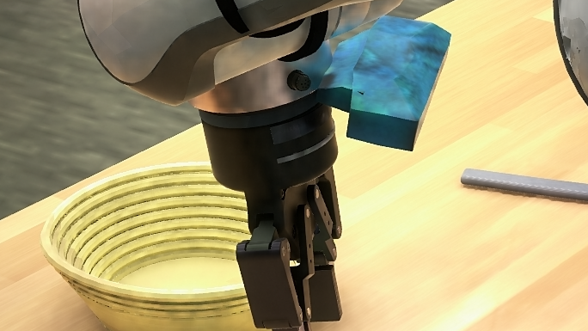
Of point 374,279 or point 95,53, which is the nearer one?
point 95,53

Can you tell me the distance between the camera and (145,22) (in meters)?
0.973

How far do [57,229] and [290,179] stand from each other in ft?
1.136

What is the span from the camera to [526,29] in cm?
195.8

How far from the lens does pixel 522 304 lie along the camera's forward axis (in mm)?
1470

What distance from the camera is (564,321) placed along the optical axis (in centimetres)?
144.8

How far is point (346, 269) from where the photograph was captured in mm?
1522

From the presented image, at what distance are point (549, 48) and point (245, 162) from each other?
2.679 ft

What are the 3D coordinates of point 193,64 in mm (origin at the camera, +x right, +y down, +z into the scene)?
(-48, -49, 973)

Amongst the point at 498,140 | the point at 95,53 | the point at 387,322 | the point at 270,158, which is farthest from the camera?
the point at 498,140

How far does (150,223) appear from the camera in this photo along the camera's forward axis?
1.529m

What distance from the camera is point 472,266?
4.997 feet

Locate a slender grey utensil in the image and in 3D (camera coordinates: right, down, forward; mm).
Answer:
(562, 186), at (217, 17, 1626)

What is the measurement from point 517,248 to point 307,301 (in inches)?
15.81

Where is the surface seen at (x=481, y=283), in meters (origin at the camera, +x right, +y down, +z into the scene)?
(0.140, 0.088, 1.500)

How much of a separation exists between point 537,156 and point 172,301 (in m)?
0.458

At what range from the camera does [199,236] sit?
60.37 inches

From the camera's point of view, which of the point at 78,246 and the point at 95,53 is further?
the point at 78,246
